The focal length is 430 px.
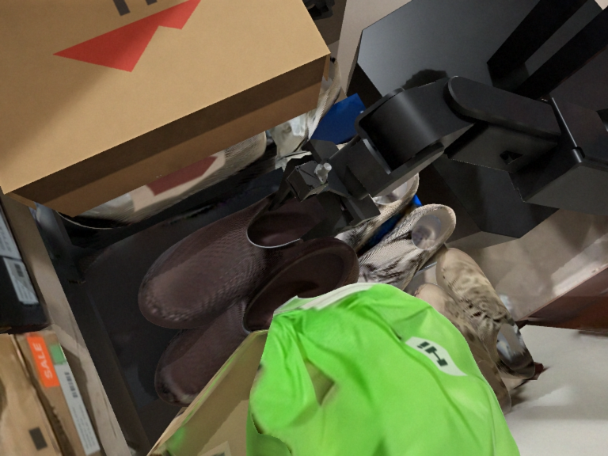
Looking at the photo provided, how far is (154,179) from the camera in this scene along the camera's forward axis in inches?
18.59

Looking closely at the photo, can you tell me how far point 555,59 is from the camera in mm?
852

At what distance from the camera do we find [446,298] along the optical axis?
0.743 m

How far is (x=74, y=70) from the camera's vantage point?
37.2 centimetres

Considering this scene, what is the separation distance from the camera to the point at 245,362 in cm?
43.7

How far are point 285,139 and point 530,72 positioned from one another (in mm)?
669

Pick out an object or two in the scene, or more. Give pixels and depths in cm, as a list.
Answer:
- sneakers [421, 235]: 75.6 cm

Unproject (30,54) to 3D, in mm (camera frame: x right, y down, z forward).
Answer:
(-238, -151, 372)

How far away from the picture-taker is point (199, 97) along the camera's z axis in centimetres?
37.4

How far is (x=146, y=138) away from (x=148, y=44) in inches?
3.29

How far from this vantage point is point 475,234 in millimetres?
992

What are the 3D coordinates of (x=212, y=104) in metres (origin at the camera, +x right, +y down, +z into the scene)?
(-0.081, -0.110, 0.380)

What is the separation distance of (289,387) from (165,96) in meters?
0.262

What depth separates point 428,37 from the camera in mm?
1022

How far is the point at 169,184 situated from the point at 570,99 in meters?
0.973

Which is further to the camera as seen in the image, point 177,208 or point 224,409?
point 177,208

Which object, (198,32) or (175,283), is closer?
(198,32)

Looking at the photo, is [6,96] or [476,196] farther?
[476,196]
